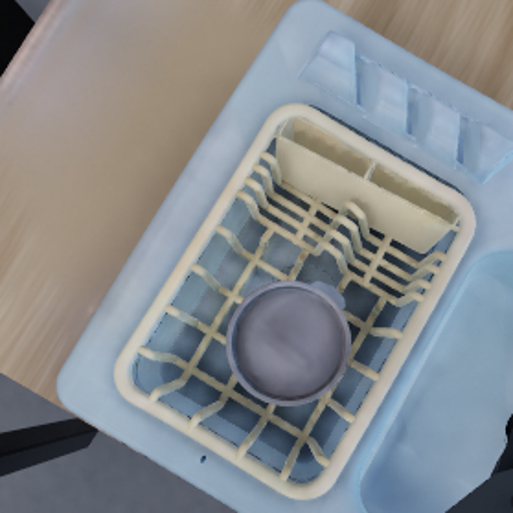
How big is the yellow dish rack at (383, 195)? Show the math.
Physical size ≈ 18.4 cm
Edges: (209, 448), (387, 150)
Apparent size = √((387 − 209)² + (448 − 150)²) = 347 px
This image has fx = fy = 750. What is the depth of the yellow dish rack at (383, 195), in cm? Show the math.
Depth = focal length × physical size / apparent size = 750 × 18.4 / 347 = 39.8 cm
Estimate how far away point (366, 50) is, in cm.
42.5
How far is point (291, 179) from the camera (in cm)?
44.2
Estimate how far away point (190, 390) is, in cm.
45.3
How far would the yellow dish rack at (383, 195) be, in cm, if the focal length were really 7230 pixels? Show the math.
Depth = focal length × physical size / apparent size = 7230 × 18.4 / 347 = 383.4 cm
